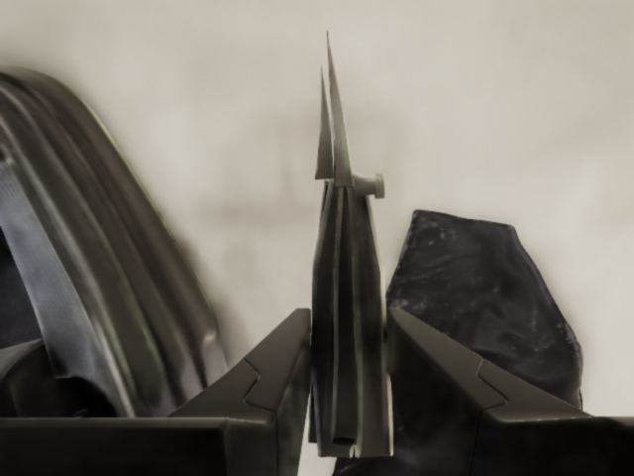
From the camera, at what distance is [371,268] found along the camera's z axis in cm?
9.4

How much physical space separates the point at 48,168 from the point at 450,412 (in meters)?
0.135

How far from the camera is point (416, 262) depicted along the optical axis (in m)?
0.169

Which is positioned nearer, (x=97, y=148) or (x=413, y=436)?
(x=413, y=436)

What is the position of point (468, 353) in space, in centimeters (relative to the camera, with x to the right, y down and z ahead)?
(3.0, 2.3, 7.7)

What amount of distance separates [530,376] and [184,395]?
15.3cm

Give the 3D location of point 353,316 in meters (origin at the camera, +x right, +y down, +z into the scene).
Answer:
(0.009, 0.020, 0.098)

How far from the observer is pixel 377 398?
104 millimetres

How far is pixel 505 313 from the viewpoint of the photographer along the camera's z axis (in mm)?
175

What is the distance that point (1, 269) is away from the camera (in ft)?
0.486

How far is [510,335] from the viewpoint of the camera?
0.176 m

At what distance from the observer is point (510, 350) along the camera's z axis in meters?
0.177

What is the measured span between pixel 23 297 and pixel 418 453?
15.8 cm

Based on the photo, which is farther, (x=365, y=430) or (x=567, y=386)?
(x=567, y=386)

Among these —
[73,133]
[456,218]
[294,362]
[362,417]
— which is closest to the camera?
[294,362]

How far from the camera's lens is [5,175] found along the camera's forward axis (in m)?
0.115
